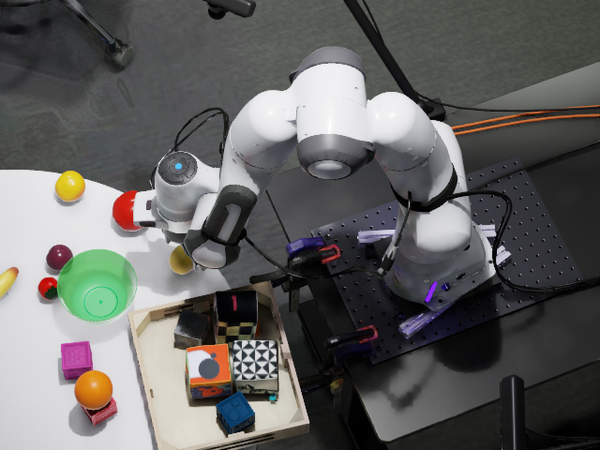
Estimate depth: the yellow peach seen at [67, 186].
I'd say 3.16m.
how far is the yellow peach seen at [67, 186] from the green bowl seen at [84, 277] in real life
About 0.19m.
Compute the norm of the vector from the swivel chair seen at [116, 49] to the spot at [447, 35].
The distance is about 0.89m.
From the camera, how far is the black white patterned cube seen at [259, 364]?
Approximately 2.96m.
Pick the nearer of the multicolored toy seen at [203, 382] and the swivel chair seen at [116, 49].
The multicolored toy, I think.
Depth estimate for the green bowl seen at [84, 277], please.
About 3.10m.
What's the z-distance of the spot at [545, 408] from the camera?
Depth: 3.81m.
